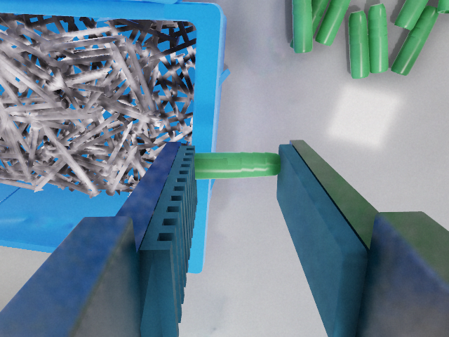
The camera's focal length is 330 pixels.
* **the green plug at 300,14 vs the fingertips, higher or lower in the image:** Higher
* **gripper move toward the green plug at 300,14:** Right 24 millimeters, then up 42 millimeters, then forward 44 millimeters
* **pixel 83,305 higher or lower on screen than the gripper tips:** Lower
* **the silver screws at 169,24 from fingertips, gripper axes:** Left 24 millimeters, then up 39 millimeters, then forward 58 millimeters
